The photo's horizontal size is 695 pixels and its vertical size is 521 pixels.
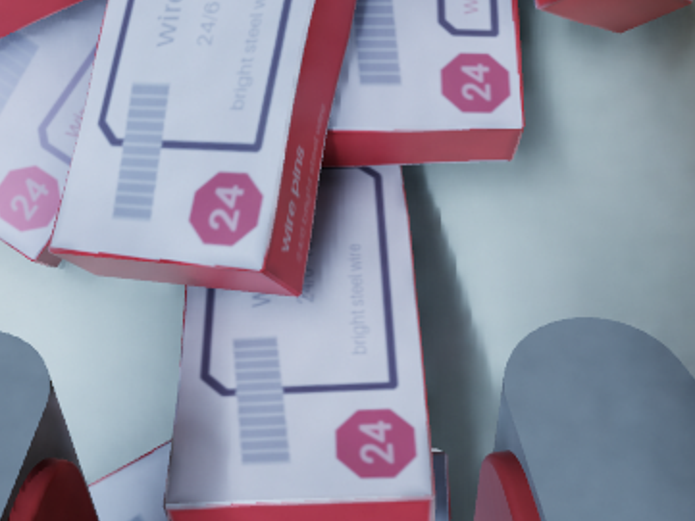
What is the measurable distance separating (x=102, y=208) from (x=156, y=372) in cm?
4.6

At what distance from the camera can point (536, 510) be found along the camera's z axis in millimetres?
102

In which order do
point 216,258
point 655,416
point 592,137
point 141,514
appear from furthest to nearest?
point 592,137 → point 141,514 → point 216,258 → point 655,416

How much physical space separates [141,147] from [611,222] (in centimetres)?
8.7

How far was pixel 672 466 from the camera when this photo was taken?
10.4cm

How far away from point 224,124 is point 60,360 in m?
0.07

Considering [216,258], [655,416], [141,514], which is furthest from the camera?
[141,514]

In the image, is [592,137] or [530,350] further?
[592,137]

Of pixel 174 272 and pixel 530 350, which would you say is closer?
pixel 530 350

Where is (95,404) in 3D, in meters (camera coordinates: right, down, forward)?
(-0.045, 0.026, 0.192)

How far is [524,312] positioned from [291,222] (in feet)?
0.19

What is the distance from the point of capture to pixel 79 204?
0.516 ft

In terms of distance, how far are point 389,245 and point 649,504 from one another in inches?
2.97

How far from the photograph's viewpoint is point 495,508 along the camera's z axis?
109 millimetres

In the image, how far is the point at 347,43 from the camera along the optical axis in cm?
16.6

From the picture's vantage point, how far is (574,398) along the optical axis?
10.9 cm

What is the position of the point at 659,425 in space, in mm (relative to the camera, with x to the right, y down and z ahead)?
(31, 16, 107)

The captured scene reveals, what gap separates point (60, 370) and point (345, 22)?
81mm

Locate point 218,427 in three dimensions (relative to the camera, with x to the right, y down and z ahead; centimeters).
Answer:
(-1.8, 2.3, 14.8)

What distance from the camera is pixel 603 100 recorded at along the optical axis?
197mm

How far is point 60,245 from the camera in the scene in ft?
0.51

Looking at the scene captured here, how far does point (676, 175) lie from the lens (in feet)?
0.64
